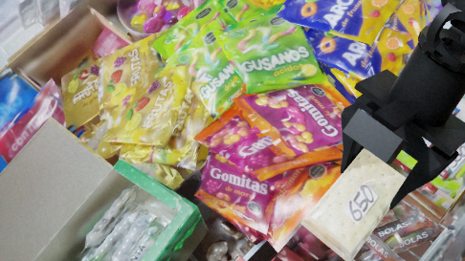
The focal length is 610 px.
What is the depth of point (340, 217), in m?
0.578
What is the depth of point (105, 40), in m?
0.889
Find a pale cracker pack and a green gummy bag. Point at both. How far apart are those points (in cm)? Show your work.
Pale cracker pack: at (368, 182), depth ≈ 58.8 cm
Green gummy bag: at (234, 8), depth ≈ 83.7 cm
Gap in the image plane ≈ 26.6 cm
Depth gap = 83.7 - 58.8 = 24.9 cm
Total distance = √(gap in the image plane² + depth gap²) = √(26.6² + 24.9²) = 36.4 cm
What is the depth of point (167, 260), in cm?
67.5
